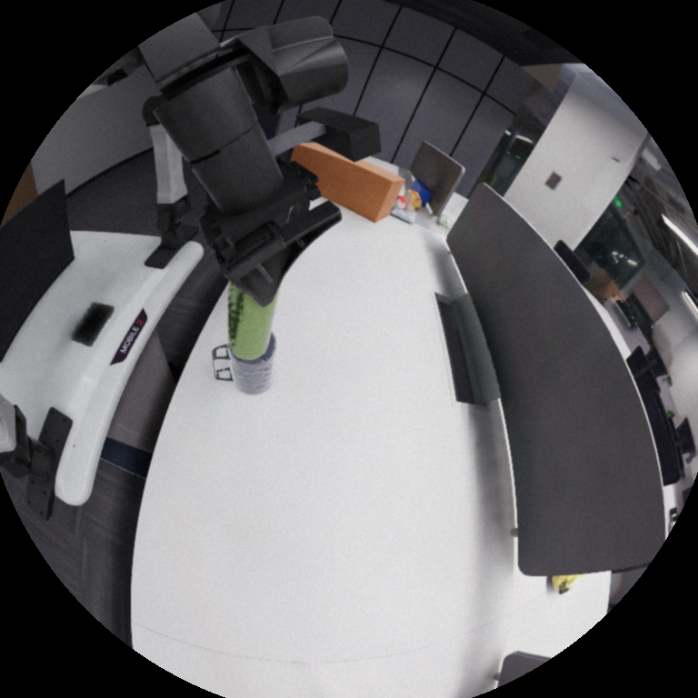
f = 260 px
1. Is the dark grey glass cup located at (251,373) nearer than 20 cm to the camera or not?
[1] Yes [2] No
[2] No
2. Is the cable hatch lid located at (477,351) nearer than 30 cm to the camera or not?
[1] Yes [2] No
[2] No
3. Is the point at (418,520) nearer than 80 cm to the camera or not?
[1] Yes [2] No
[1] Yes
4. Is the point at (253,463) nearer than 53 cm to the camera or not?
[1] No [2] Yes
[2] Yes
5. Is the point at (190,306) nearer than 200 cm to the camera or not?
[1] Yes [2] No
[1] Yes
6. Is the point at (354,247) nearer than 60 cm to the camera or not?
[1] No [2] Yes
[1] No
